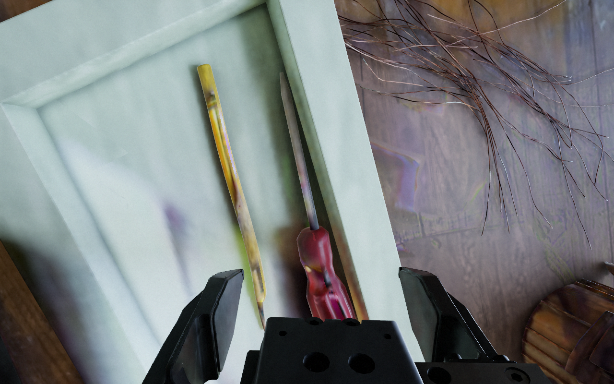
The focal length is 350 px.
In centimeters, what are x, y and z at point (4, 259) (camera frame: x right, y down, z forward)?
(-20.1, 4.5, 23.6)

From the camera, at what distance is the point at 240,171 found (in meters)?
0.217

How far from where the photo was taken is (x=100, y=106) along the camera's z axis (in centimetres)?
19.5

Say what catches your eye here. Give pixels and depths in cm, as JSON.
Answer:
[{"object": "screwdriver", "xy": [326, 290], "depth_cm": 21.5}, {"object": "pencil", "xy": [209, 77], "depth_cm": 19.8}, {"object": "tangled wires", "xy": [541, 72], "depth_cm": 29.9}]

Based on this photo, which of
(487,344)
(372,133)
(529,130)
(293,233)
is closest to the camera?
(487,344)

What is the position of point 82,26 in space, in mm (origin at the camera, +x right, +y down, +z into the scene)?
(-103, -76, 163)

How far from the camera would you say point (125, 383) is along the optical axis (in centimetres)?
18.9

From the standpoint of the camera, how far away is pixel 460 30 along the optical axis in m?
0.286

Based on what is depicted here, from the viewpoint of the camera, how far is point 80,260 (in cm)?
17.6

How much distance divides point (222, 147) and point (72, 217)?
0.275 ft

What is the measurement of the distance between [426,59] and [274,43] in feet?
0.431

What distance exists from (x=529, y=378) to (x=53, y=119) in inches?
9.23

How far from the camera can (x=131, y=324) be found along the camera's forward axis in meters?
0.195

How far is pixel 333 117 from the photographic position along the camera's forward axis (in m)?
0.195

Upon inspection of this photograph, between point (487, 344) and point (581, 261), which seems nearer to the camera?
point (487, 344)

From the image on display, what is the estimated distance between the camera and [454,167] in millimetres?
302

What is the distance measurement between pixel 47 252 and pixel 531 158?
0.363 meters

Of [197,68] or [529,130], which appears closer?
[197,68]
